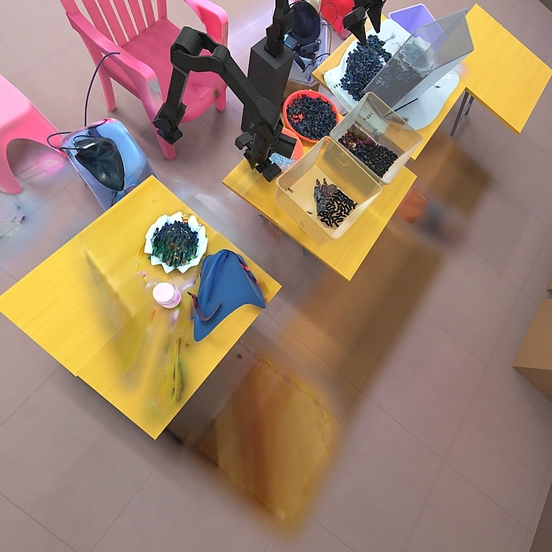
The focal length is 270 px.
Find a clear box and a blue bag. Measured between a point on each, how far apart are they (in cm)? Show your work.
Clear box: pixel (381, 127), depth ≈ 113.8 cm
Blue bag: pixel (237, 290), depth ≈ 80.9 cm
Difference across the image ≈ 86.0 cm
Depth difference = 113.8 - 80.9 = 32.9 cm
Straight-line distance = √(difference across the image² + depth difference²) = √(86.0² + 32.9²) = 92.1 cm
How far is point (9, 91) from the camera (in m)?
1.10
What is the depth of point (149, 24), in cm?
127.4
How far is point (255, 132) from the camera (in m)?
0.83
